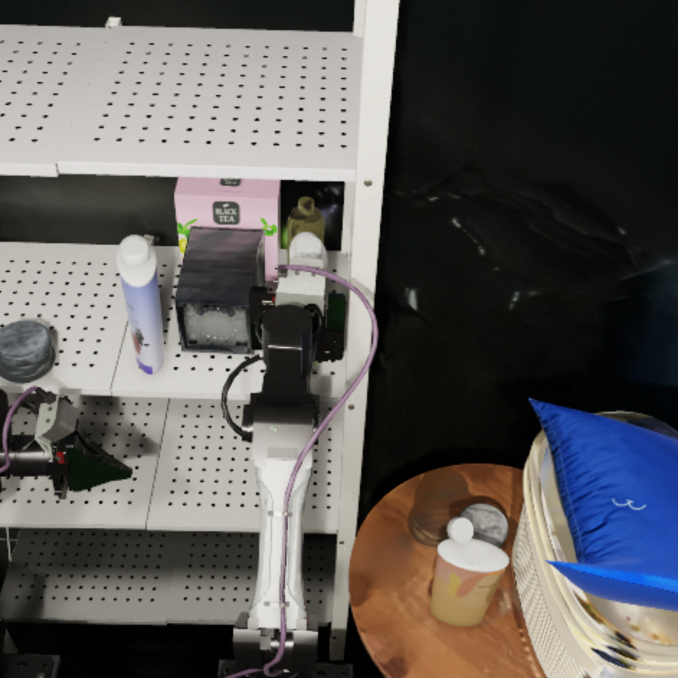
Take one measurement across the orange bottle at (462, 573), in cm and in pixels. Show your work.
Real span ≈ 10.5 cm
Endpoints: (436, 561), (496, 589)
Apparent span = √((496 − 436)² + (589 − 561)²) = 66 px
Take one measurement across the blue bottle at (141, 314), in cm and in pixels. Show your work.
Real span ≈ 21.0 cm
Endpoints: (134, 234), (147, 374)
Apparent span = √((147 − 134)² + (374 − 234)²) = 141 px
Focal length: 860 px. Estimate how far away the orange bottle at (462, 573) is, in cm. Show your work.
Depth = focal length × real span ÷ apparent span = 860 × 10.5 ÷ 66 = 136.8 cm
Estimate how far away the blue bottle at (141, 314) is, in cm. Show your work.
Depth = focal length × real span ÷ apparent span = 860 × 21.0 ÷ 141 = 128.1 cm
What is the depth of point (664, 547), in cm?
109.3
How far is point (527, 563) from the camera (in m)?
1.350
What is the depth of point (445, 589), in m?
1.334
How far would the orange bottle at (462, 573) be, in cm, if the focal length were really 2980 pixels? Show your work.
Depth = focal length × real span ÷ apparent span = 2980 × 10.5 ÷ 66 = 474.1 cm
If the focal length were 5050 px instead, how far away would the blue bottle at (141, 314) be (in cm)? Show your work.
Depth = focal length × real span ÷ apparent span = 5050 × 21.0 ÷ 141 = 752.1 cm
